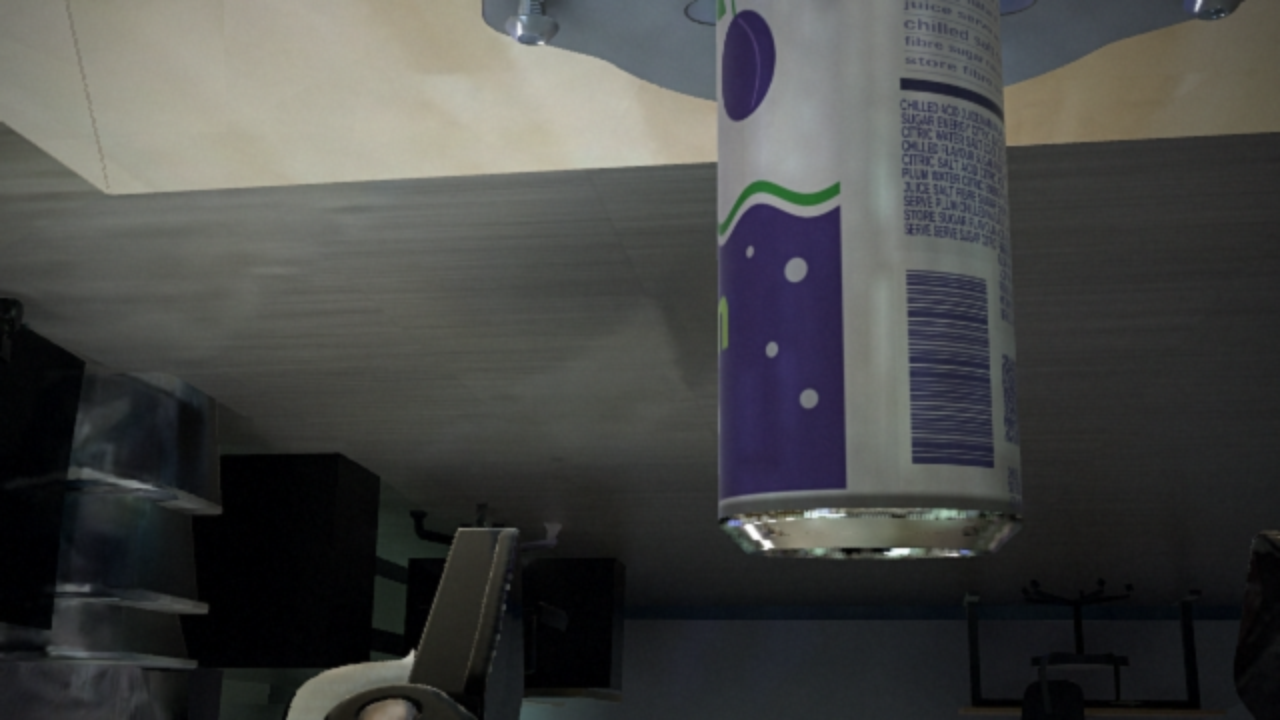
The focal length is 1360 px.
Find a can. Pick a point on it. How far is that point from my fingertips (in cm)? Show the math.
Where the fingertips would meet: pixel (868, 555), depth ≈ 17.2 cm
Can: pixel (855, 239), depth ≈ 22.4 cm
Ahead = object depth - fingertip depth = 22.4 - 17.2 = 5.2 cm
Right of the fingertips ≈ 0.7 cm
Down from the fingertips ≈ -4.5 cm
Distance = sqrt(ahead^2 + right^2 + down^2) = sqrt(5.2^2 + 0.7^2 + (-4.5)^2) = 6.9 cm
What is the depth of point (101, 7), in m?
0.389
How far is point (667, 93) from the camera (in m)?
0.436
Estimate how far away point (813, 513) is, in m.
0.218
